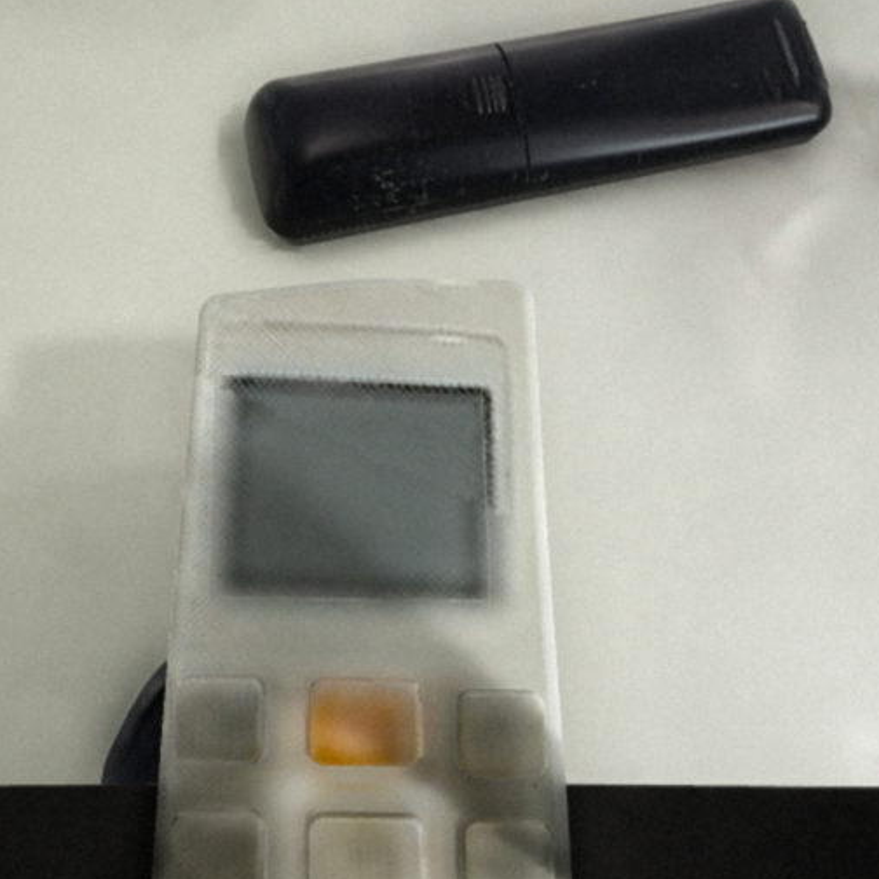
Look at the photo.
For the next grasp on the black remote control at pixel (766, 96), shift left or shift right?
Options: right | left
right
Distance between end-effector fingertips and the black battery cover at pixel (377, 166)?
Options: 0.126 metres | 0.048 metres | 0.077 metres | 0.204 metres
0.126 metres
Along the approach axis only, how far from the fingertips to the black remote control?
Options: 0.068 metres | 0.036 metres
0.036 metres
